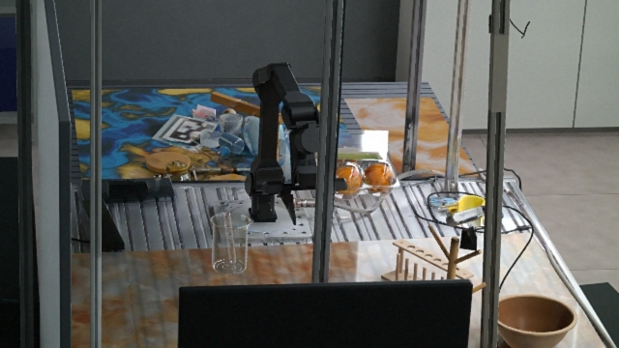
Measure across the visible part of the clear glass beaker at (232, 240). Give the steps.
Physical size ≈ 14.8 cm
Edges: (232, 211), (232, 274)
Size in pixels = 274 - 211 = 63 px
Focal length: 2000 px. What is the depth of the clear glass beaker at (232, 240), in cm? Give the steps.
Depth = focal length * physical size / size in pixels = 2000 * 14.8 / 63 = 469.8 cm
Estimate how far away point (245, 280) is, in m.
4.620
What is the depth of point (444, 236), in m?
4.898
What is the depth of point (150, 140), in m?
5.643
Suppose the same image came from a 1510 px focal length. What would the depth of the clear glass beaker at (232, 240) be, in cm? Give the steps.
Depth = focal length * physical size / size in pixels = 1510 * 14.8 / 63 = 354.7 cm
